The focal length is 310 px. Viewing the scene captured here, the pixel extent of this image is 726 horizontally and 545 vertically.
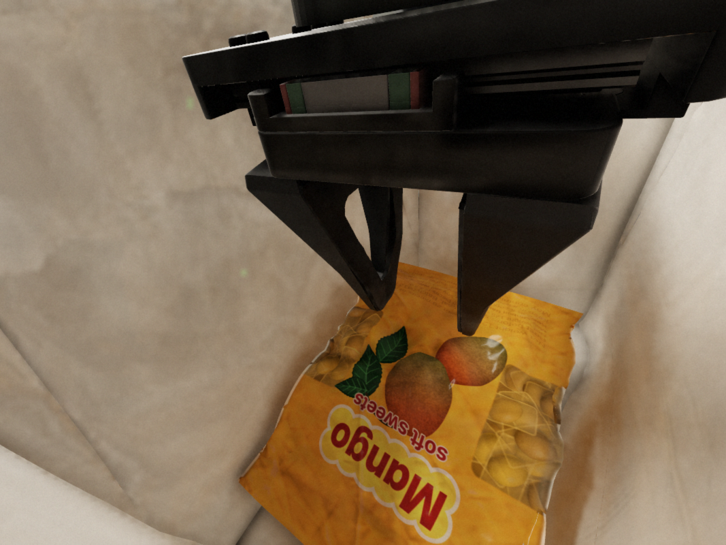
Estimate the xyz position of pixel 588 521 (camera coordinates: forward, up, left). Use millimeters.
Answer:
(136, -103, -92)

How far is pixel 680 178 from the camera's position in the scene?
0.15 metres

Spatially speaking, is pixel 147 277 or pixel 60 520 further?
pixel 147 277

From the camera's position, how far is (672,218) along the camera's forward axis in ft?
0.50

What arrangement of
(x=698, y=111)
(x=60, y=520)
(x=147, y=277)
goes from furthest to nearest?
(x=698, y=111) → (x=147, y=277) → (x=60, y=520)

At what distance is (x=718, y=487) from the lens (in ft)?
0.26

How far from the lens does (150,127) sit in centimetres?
12.1

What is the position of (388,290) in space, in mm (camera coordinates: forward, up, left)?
(142, -8, -11)

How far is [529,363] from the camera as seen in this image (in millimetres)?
168

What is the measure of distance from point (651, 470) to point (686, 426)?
0.82 inches

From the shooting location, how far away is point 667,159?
0.548 feet

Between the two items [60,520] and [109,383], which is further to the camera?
[109,383]

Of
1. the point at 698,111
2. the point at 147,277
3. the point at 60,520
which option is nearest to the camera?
the point at 60,520

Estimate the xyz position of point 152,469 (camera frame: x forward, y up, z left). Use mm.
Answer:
(121, -79, 85)

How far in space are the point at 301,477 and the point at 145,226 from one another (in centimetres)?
14.0

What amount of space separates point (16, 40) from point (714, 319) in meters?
0.23

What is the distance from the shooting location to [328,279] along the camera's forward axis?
9.67 inches

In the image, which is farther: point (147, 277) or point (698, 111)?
point (698, 111)

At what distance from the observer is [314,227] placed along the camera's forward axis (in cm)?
9.3

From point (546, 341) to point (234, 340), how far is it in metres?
0.17

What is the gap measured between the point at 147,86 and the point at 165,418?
0.13 m

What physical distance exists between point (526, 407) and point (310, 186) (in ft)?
0.46

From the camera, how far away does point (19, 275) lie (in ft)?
0.28
